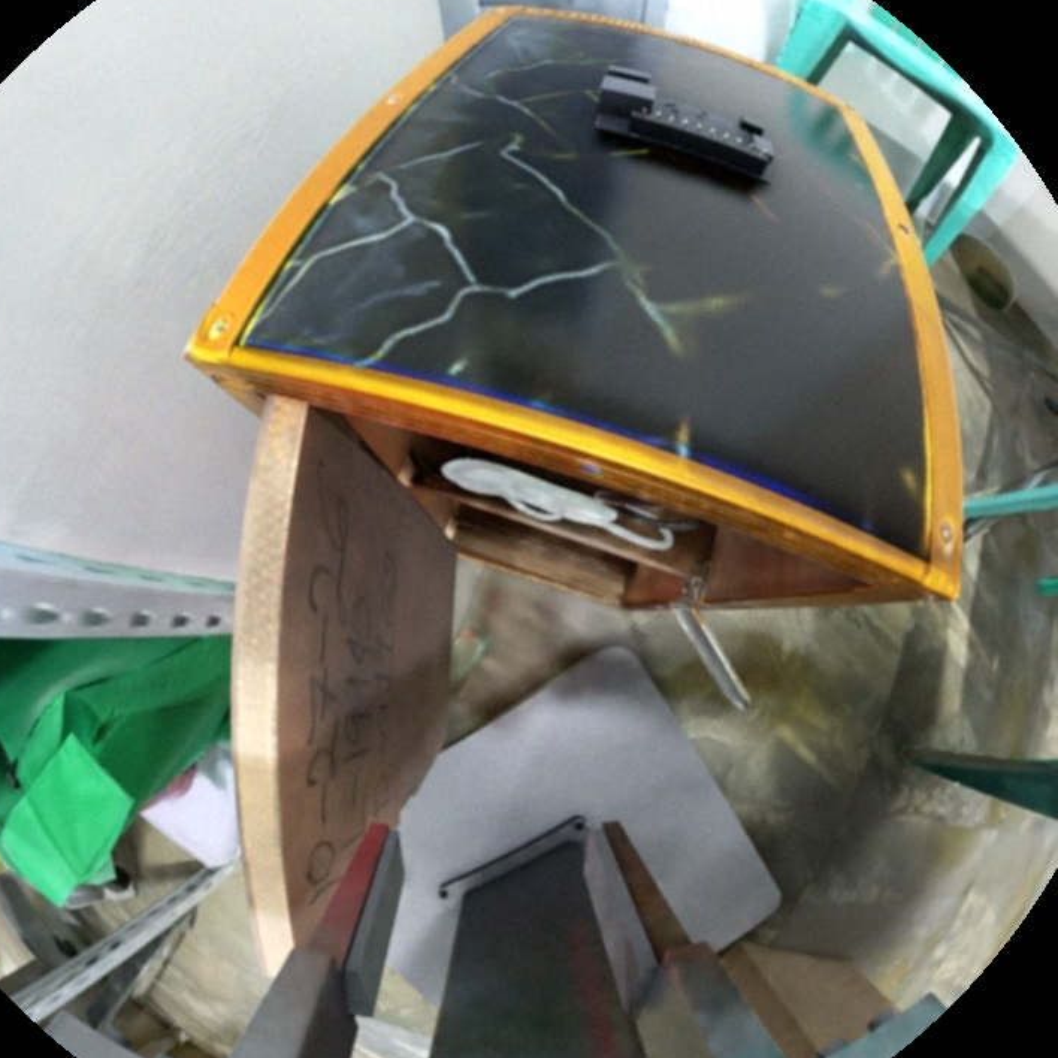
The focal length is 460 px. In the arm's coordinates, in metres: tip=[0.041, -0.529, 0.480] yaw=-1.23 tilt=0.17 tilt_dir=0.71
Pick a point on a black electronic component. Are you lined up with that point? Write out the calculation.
Black electronic component: at (710, 141)
Spot straight below the gripper: (510, 659)
Offset right in the picture ≈ 0.078 m
Offset up in the picture ≈ 0.210 m
Picture right, in the arm's axes = (cos(yaw), sin(yaw)) = (cos(-1.23), sin(-1.23)) = (0.334, -0.942)
Picture up, in the arm's axes = (-sin(yaw), cos(yaw)) = (0.942, 0.334)
Move = offset right × picture right + offset up × picture up = 0.078 × (0.334, -0.942) + 0.210 × (0.942, 0.334) = (0.224, -0.003) m
Target = tip + move = (0.041, -0.529) + (0.224, -0.003) = (0.265, -0.532) m
Length of the move = √(0.224² + (-0.003)²) = 0.224 m
Lined up (within 0.02 m)? 0.224 ≥ 0.02, so no
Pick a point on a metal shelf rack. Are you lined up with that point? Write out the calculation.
Metal shelf rack: at (11, 585)
Spot straight below the gripper: (510, 659)
Offset right in the picture ≈ -0.217 m
Offset up in the picture ≈ 0.056 m
Picture right, in the arm's axes = (cos(yaw), sin(yaw)) = (cos(-1.23), sin(-1.23)) = (0.334, -0.942)
Picture up, in the arm's axes = (-sin(yaw), cos(yaw)) = (0.942, 0.334)
Move = offset right × picture right + offset up × picture up = -0.217 × (0.334, -0.942) + 0.056 × (0.942, 0.334) = (-0.020, 0.223) m
Target = tip + move = (0.041, -0.529) + (-0.020, 0.223) = (0.021, -0.306) m
Length of the move = √((-0.020)² + 0.223²) = 0.224 m
Lined up (within 0.02 m)? 0.224 ≥ 0.02, so no
